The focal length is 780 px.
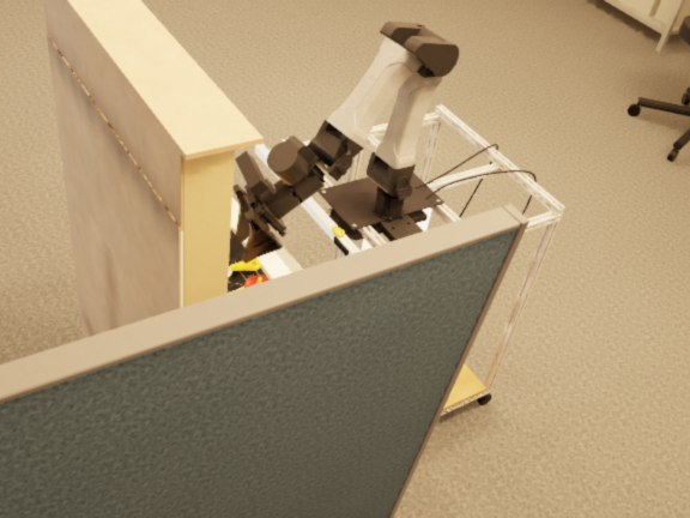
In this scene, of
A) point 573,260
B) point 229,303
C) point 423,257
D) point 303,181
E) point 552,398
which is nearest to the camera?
point 229,303

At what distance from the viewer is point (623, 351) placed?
2444 mm

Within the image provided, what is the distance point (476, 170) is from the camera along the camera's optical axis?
184.2 centimetres

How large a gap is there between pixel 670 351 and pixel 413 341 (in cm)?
159.7

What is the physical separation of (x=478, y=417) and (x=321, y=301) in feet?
4.343

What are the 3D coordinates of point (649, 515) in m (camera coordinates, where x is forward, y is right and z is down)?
(2.007, 0.787, 0.661)

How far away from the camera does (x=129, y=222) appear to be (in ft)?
4.305

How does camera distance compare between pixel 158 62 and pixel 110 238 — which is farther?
pixel 110 238

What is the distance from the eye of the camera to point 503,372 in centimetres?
231.0

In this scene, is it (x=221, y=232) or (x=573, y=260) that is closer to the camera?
(x=221, y=232)

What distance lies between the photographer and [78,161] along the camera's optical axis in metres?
1.512

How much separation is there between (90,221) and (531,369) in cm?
137.5

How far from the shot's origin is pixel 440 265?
1068 mm

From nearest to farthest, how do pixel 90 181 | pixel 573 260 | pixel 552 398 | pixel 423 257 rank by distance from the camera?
pixel 423 257, pixel 90 181, pixel 552 398, pixel 573 260

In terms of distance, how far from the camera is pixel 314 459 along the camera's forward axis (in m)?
1.292

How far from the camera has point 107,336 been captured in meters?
0.849

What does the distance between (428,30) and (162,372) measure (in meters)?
0.822

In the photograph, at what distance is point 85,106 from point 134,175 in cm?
22.9

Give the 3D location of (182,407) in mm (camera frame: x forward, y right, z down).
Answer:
(965, -200, 182)

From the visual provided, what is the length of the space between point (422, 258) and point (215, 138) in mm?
318

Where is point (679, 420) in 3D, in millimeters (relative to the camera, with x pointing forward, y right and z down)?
(2263, 976, 469)

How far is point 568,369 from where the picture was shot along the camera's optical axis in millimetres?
2353

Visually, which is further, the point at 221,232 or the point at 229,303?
the point at 221,232
